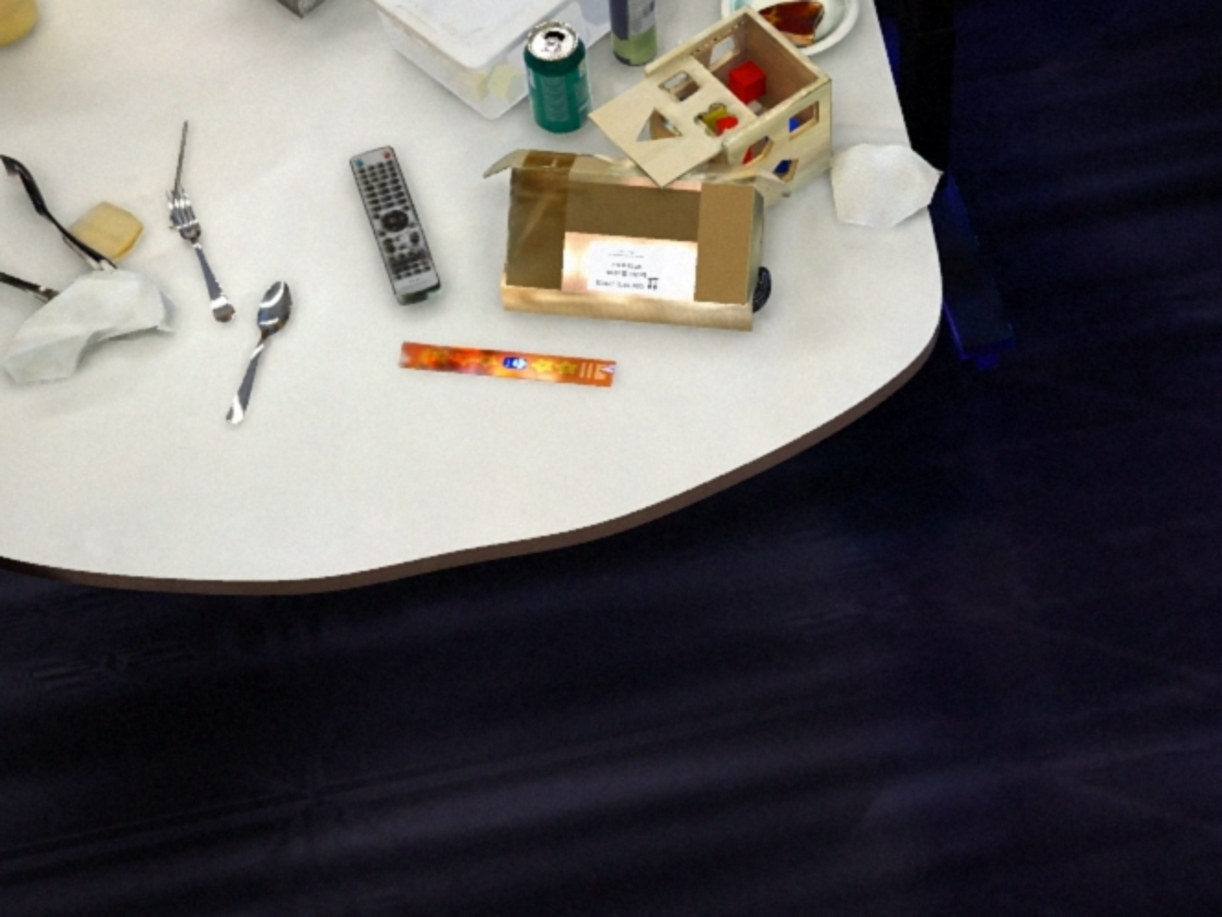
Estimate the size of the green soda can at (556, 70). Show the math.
Physical size ≈ 12.7 cm
Opposite edges: (549, 22), (566, 134)
Size in pixels = √((566 − 549)² + (134 − 22)²) = 113 px
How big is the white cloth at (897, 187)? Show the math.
Physical size ≈ 10.9 cm
Opposite edges: (832, 181), (934, 191)
Size in pixels = √((934 − 832)² + (191 − 181)²) = 102 px
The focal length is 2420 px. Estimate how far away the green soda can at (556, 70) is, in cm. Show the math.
Distance from the camera = focal length × physical size / size in pixels = 2420 × 12.7 / 113 = 272.0 cm
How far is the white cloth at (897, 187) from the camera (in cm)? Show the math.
Distance from the camera = focal length × physical size / size in pixels = 2420 × 10.9 / 102 = 258.6 cm
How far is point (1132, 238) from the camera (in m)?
3.438
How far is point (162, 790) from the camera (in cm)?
304.6
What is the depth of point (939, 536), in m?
3.184
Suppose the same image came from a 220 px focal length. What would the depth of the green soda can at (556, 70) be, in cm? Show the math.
Distance from the camera = focal length × physical size / size in pixels = 220 × 12.7 / 113 = 24.7 cm
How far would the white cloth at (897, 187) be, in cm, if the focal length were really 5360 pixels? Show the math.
Distance from the camera = focal length × physical size / size in pixels = 5360 × 10.9 / 102 = 572.8 cm
